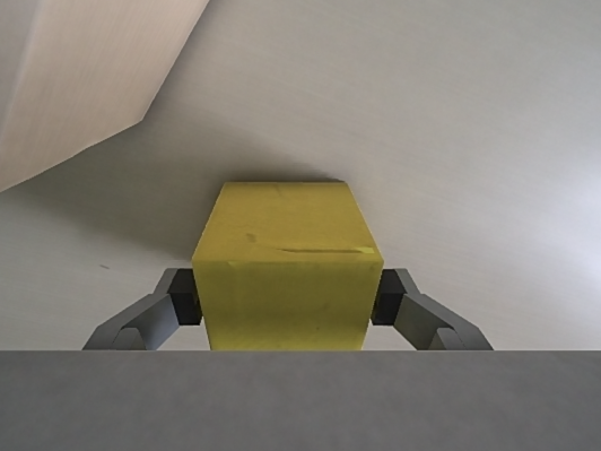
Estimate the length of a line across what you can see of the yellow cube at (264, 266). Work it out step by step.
Real size ~ 5.8 cm
Edges: (192, 266), (382, 266)
Size in pixels = 382 - 192 = 190 px
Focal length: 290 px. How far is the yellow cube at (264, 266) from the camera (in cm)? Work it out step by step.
Distance from the camera = focal length * real size / size in pixels = 290 * 5.8 / 190 = 8.9 cm
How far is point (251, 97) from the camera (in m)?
0.119
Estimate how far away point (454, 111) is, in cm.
12.2
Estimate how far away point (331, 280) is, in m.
0.092
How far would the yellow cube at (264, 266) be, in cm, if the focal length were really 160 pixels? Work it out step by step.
Distance from the camera = focal length * real size / size in pixels = 160 * 5.8 / 190 = 4.9 cm
